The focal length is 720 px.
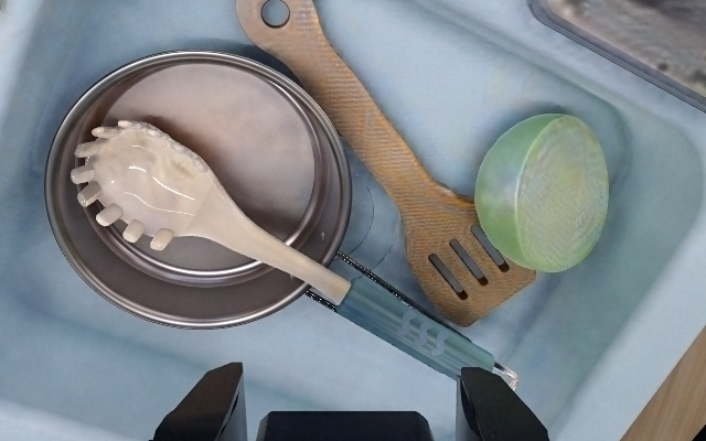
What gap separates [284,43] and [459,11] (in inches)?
2.70

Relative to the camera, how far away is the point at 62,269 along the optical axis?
0.894 feet

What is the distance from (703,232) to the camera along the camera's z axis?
0.759ft

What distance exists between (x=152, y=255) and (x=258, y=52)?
86 millimetres

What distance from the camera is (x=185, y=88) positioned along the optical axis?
24.9 cm

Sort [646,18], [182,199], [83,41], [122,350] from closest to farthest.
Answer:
[646,18], [83,41], [182,199], [122,350]

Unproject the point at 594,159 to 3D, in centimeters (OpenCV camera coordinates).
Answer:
(8.5, -2.2, 25.4)

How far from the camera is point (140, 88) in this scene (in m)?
0.246

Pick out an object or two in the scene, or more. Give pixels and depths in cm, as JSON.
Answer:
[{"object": "brown wooden spatula", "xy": [435, 230], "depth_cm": 27.6}, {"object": "pasta fork", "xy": [185, 186], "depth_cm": 25.2}, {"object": "green toy half cabbage", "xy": [528, 224], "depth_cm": 24.0}]

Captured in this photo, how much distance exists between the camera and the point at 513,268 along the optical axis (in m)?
0.286

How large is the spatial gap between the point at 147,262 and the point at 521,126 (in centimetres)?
14.6

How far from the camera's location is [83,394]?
0.811 feet

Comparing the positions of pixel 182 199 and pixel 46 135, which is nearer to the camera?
pixel 46 135

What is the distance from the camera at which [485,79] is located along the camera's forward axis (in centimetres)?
26.2

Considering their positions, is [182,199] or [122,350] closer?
[182,199]

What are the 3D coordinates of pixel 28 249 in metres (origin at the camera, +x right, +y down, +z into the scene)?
(-0.117, 0.011, 0.259)

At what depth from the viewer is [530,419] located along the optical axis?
15.9 centimetres

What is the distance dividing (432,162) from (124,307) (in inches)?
4.86
